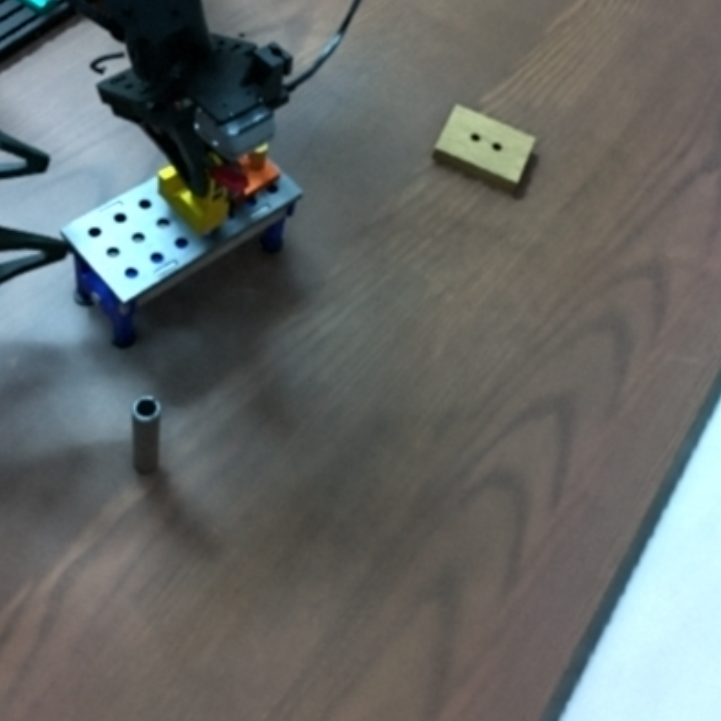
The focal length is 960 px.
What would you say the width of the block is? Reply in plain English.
The estimated width of the block is 9.1 centimetres.
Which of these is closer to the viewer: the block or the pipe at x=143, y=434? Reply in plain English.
The nearer to the camera, of the block and the pipe at x=143, y=434, is the pipe.
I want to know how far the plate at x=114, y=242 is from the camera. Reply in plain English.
In this image, the depth of the plate at x=114, y=242 is roughly 75.6 centimetres.
